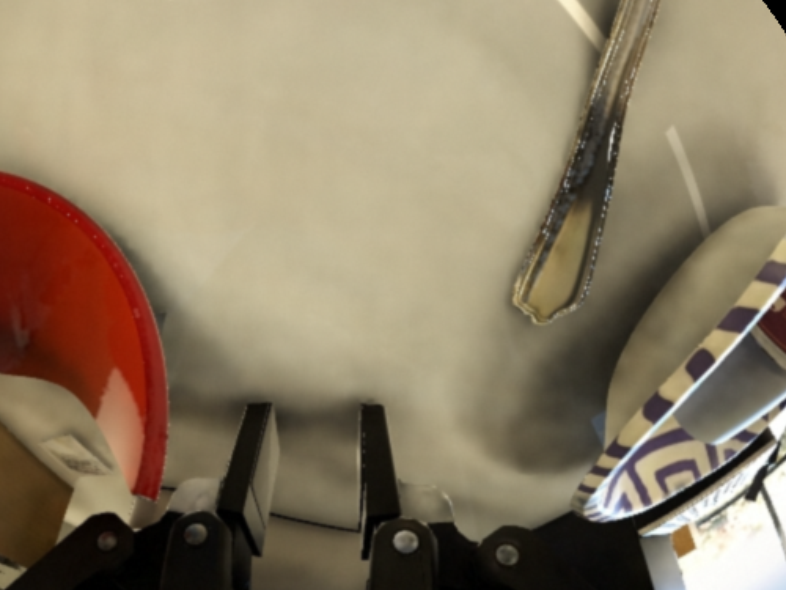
Prompt: is the point at (36,425) left of the jaws
A: Yes
B: No
Response: A

Prompt: For alignment with the point at (200,447), is a left correction of the hand required?
A: No
B: Yes
Response: B

Prompt: Euclidean distance, fingertips → the point at (495,469)?
A: 5.7 cm
B: 8.6 cm
Response: B

Prompt: What up/down adjustment of the end effector, in its own frame, centers it on the point at (200,447), in cm?
Response: 2.0 cm down.

Prompt: In the approach direction, what's the distance between the fingertips and the point at (200,447), in cm?
Response: 0.7 cm.

